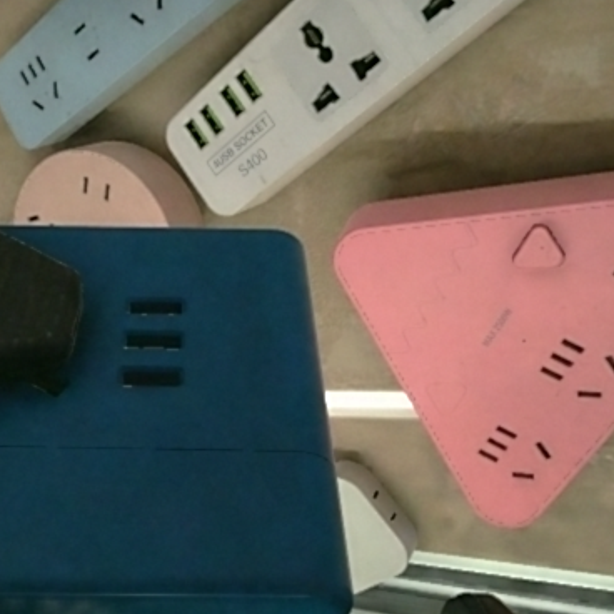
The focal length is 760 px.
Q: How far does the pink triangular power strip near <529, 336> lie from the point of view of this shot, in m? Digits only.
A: 0.280
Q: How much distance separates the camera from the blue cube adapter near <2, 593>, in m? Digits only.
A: 0.073
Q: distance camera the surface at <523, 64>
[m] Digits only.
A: 0.288
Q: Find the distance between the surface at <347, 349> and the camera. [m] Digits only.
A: 0.352
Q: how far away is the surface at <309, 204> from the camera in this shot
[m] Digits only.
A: 0.337
